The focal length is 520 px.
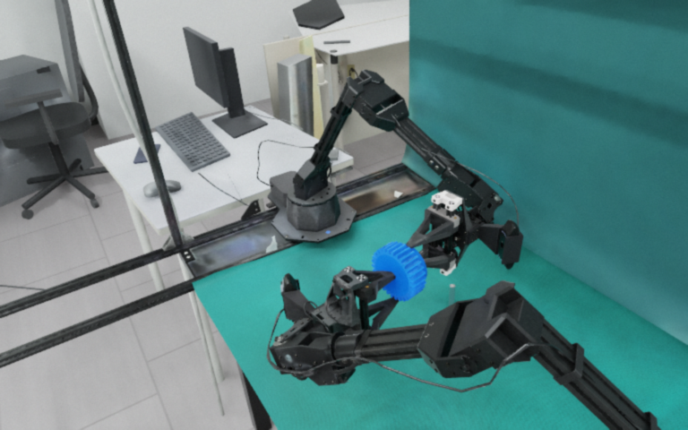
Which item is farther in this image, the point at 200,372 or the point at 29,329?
the point at 29,329

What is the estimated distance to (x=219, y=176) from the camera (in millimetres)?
1681

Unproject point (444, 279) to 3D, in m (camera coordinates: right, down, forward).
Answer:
(0.225, 0.143, 1.156)

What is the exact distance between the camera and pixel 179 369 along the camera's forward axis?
76.45 inches

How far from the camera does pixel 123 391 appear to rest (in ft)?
6.147

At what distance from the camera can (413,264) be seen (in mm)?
833

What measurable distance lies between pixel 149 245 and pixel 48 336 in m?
1.119

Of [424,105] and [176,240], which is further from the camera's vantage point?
[424,105]

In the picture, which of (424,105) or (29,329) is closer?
(424,105)

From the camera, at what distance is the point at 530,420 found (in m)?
0.845

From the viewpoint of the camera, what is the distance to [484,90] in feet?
4.005

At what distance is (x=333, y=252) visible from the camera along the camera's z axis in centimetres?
126.8

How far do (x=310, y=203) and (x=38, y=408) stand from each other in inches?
53.69

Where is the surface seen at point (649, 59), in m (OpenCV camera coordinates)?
(0.516, -0.262, 0.872)

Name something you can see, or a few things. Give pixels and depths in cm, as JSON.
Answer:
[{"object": "keyboard", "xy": [189, 131], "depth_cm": 199.3}, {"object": "blue gear", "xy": [413, 278], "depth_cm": 82.9}]

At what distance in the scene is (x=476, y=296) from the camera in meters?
1.103

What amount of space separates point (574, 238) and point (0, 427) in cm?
192.6

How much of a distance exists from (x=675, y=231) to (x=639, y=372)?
25.9 cm
